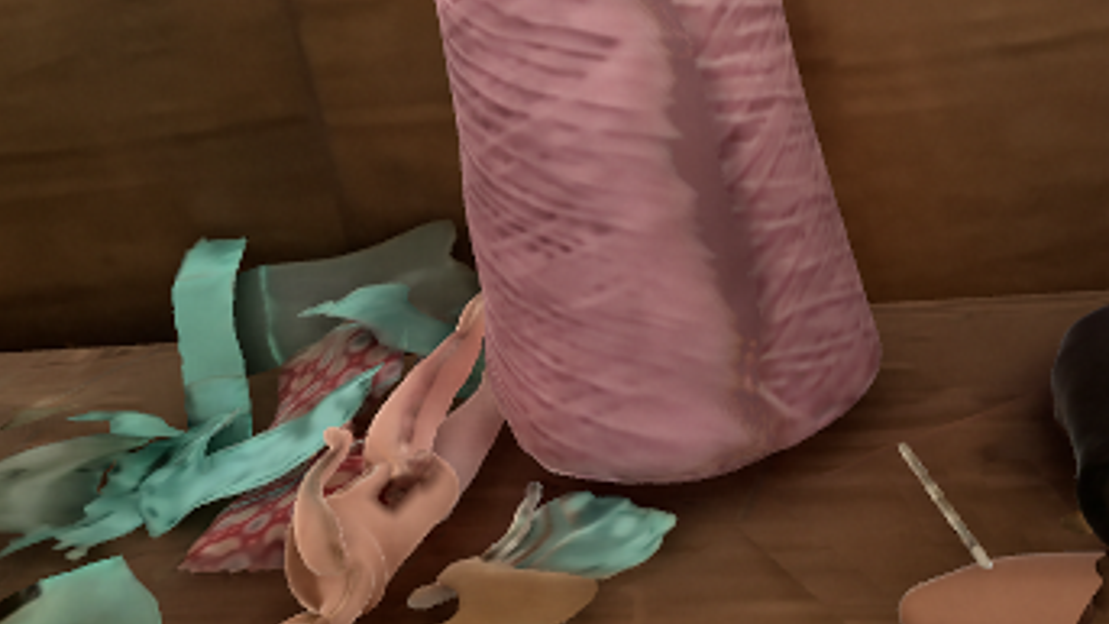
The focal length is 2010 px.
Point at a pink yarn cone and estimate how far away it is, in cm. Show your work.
Location: (577, 153)
Edges: (465, 217), (814, 132)
Size in the image = √((814 − 465)² + (217 − 132)²) = 359 px
True size ≈ 11.2 cm
Depth = focal length × true size ÷ size in the image = 2010 × 11.2 ÷ 359 = 62.7 cm
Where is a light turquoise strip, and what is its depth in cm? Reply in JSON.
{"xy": [208, 282], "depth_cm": 78.6}
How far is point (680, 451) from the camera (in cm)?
61.5
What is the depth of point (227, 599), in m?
0.63
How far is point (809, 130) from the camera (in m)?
0.63
